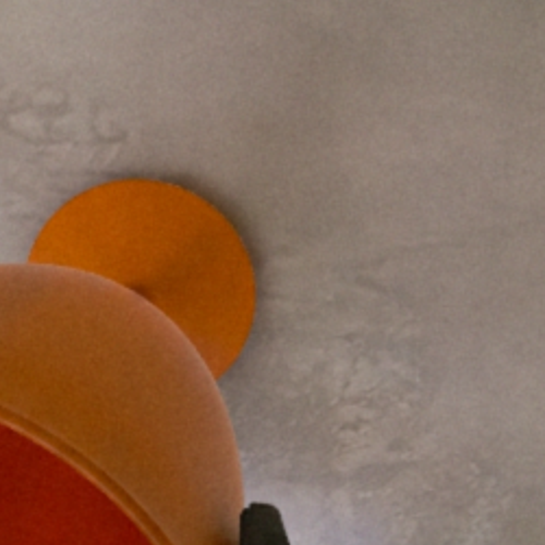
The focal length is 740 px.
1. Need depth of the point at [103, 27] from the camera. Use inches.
8.9
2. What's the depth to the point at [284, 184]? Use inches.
9.3
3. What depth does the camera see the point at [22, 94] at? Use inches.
9.1
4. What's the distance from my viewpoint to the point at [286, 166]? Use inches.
9.3
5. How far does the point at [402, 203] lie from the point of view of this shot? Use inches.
9.4
